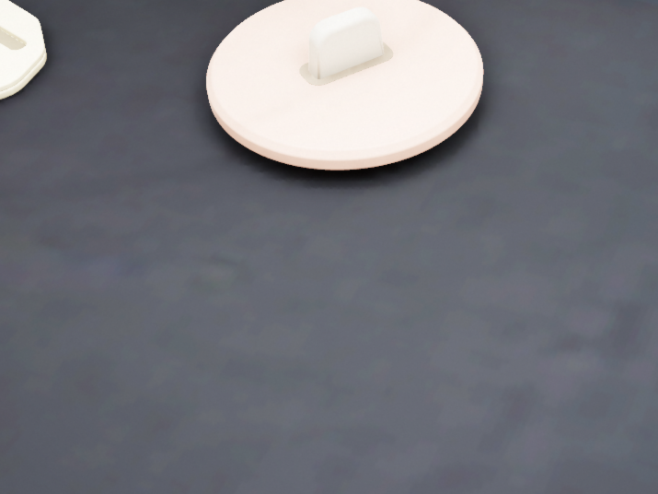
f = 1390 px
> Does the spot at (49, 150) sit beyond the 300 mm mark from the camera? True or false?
true
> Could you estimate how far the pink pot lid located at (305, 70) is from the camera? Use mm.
493 mm
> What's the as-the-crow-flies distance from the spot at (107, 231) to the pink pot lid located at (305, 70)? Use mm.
92 mm
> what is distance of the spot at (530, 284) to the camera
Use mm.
433 mm
